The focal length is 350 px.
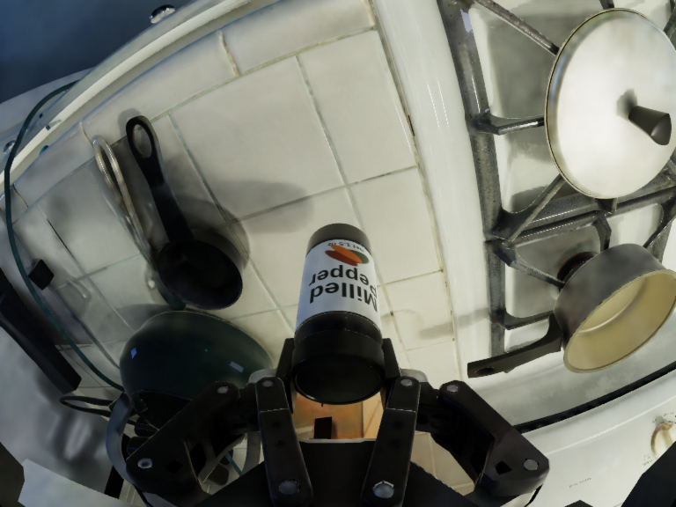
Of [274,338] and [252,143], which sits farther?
[274,338]

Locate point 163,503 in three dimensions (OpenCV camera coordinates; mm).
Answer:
(-56, 80, 81)

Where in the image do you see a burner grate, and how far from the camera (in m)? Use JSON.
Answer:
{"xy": [459, 34], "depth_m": 0.198}

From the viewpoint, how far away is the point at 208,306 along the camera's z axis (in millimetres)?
327

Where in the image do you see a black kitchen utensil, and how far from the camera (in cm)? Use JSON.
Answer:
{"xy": [202, 267], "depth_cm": 32.7}

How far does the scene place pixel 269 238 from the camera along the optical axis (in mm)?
307

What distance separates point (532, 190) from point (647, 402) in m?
0.335

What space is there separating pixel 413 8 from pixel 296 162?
147 millimetres

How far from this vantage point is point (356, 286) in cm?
17.6

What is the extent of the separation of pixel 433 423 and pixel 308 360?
59 mm

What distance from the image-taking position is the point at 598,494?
26.5cm

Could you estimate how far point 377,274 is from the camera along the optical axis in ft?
1.078

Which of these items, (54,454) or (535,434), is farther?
(54,454)

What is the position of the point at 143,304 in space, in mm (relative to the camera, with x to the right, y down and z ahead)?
(-234, 61, 368)

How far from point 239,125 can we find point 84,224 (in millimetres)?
215

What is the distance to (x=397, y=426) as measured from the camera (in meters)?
0.104

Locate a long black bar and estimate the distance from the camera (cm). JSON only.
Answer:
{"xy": [9, 312], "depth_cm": 33.7}

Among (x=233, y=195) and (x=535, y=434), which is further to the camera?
(x=535, y=434)

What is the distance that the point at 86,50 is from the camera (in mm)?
919

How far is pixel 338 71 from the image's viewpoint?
0.220 m
